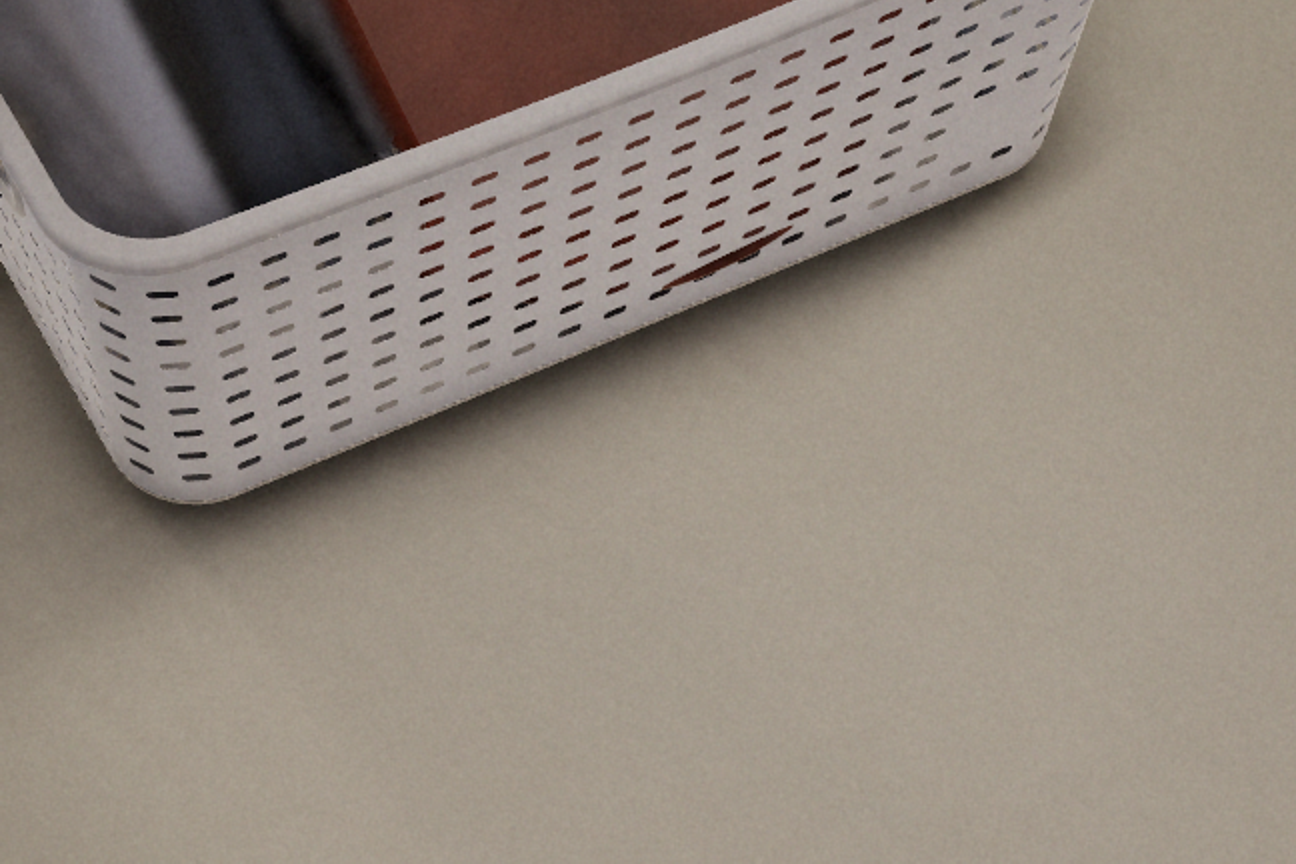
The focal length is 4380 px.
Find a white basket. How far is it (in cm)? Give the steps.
Location: (225, 445)
Opposite edges: (30, 313), (1053, 112)
Size in pixels = sqrt((1053 - 30)^2 + (313 - 112)^2) = 1043 px
Real size ≈ 19.5 cm
Distance = focal length * real size / size in pixels = 4380 * 19.5 / 1043 = 81.9 cm
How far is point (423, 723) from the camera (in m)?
0.758
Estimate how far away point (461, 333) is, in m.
0.773
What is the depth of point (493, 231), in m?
0.749
